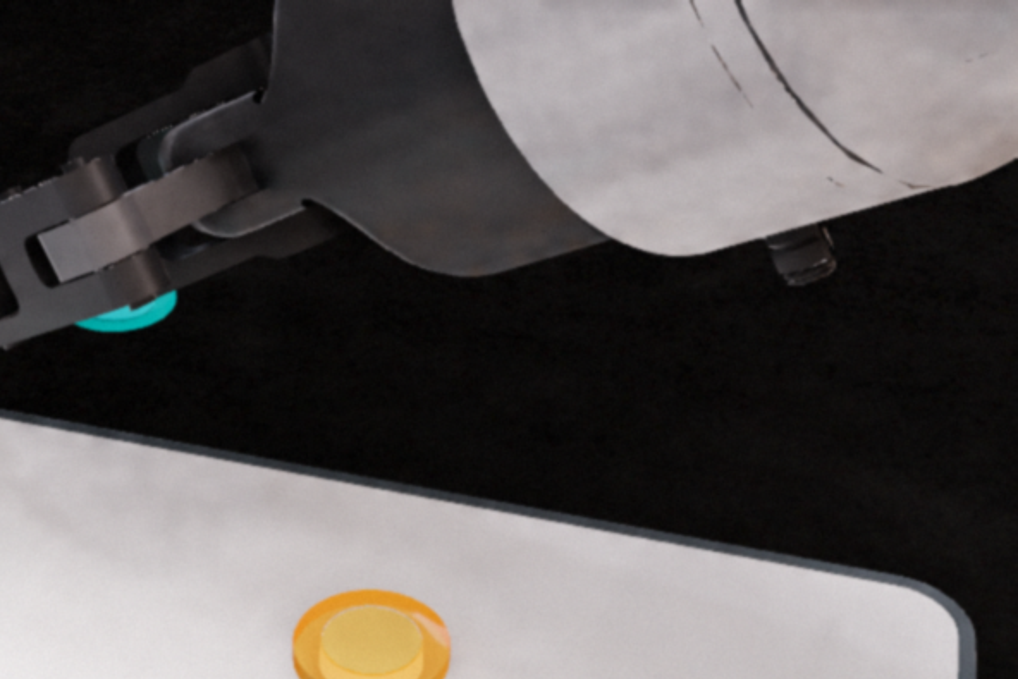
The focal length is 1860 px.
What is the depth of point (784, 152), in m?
0.258
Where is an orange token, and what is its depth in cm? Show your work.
Pixel: (411, 666)
Opposite edges: (292, 650), (450, 650)
Size in the image = 450 - 292 = 158 px
Real size ≈ 2.8 cm
Distance from the camera = focal length * real size / size in the image = 1860 * 2.8 / 158 = 33.0 cm
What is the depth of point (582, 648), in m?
0.344
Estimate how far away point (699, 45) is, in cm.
25.0
